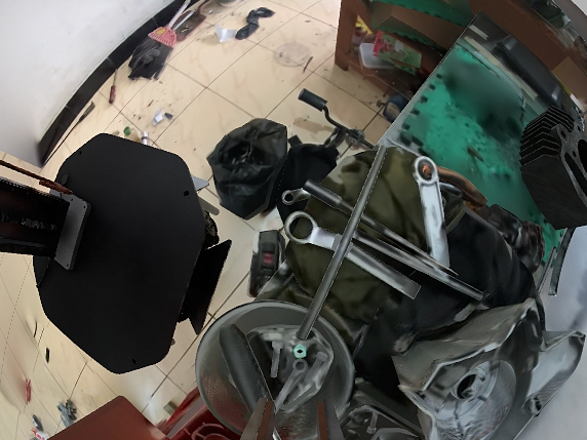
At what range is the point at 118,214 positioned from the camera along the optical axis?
50.4 centimetres

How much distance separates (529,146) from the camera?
0.230 m

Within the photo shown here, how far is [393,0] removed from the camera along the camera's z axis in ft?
1.495

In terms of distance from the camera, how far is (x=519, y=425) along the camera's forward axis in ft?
0.409

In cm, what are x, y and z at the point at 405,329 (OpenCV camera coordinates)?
(10.2, 10.1, 21.6)

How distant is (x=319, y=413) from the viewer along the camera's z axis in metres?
0.092

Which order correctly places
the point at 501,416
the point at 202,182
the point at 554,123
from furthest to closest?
the point at 202,182
the point at 554,123
the point at 501,416

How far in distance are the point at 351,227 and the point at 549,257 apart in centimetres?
31.5

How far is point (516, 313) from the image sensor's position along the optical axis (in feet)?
0.451

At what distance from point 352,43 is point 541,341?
0.973m

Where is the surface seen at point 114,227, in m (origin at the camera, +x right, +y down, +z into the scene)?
(-0.396, 0.013, 0.499)

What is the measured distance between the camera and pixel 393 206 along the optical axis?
0.762ft

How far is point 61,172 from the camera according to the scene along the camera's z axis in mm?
536

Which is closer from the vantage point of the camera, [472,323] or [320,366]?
[472,323]

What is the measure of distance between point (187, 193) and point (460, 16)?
2.585 ft

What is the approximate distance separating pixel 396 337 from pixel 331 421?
0.516 feet

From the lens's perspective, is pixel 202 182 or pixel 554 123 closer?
pixel 554 123

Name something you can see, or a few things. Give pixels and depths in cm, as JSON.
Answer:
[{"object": "silver engine side cover", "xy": [492, 388], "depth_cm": 18.0}, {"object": "dark finned cylinder block", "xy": [545, 148], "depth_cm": 19.5}, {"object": "black plastic bag", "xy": [243, 176], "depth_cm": 73.8}, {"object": "silver wrench", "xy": [435, 221], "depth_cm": 23.1}]
